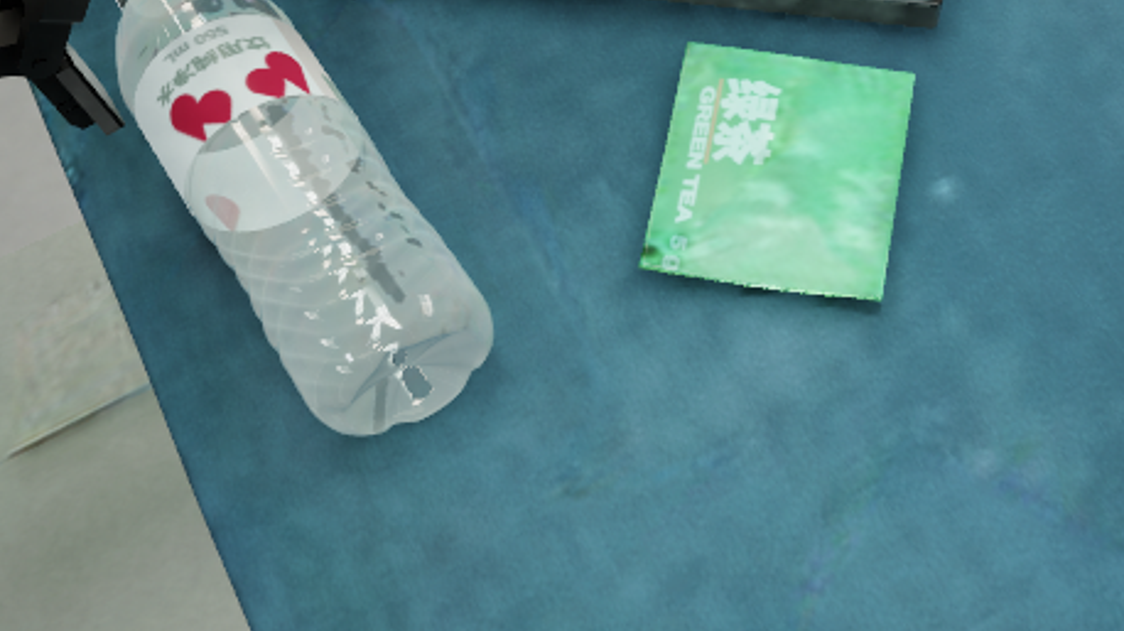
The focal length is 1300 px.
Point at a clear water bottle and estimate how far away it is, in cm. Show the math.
Pixel: (315, 268)
Opposite edges: (211, 242), (368, 133)
Size in pixels = √((368 − 211)² + (242 − 133)²) = 191 px
True size ≈ 6.3 cm
Distance = focal length × true size ÷ size in pixels = 1300 × 6.3 ÷ 191 = 42.9 cm
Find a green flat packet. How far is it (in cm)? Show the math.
Pixel: (820, 209)
Opposite edges: (663, 154), (897, 189)
Size in pixels = √((897 − 663)² + (189 − 154)²) = 237 px
True size ≈ 8.6 cm
Distance = focal length × true size ÷ size in pixels = 1300 × 8.6 ÷ 237 = 47.2 cm
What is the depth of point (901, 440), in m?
0.432
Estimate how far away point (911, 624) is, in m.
0.406
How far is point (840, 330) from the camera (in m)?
0.451
